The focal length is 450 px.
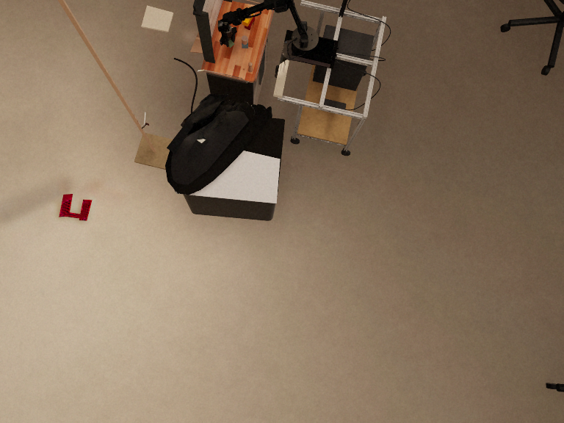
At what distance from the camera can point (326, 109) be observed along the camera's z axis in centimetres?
212.7

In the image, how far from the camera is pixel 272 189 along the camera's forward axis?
6.796 ft

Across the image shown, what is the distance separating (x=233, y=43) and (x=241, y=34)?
11.3 cm

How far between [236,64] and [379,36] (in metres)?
0.707

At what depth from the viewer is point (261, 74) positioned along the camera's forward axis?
240.0cm

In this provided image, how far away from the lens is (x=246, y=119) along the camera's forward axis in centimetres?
206.2

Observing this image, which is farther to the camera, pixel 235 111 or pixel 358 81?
pixel 358 81

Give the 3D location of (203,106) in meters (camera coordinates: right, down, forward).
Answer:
(-0.356, -0.479, 2.069)

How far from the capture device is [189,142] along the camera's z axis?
6.732 feet

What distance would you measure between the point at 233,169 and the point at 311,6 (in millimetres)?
910

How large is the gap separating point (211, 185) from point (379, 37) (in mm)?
1082

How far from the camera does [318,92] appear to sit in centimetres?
253.3

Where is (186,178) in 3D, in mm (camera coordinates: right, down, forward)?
(-425, -146, 2031)

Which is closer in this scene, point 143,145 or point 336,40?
point 336,40

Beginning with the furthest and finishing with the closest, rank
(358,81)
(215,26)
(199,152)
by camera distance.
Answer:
(358,81)
(215,26)
(199,152)

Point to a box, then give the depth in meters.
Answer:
[258,166], 2.090 meters

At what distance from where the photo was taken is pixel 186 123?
2057mm

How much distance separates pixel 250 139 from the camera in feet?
6.888
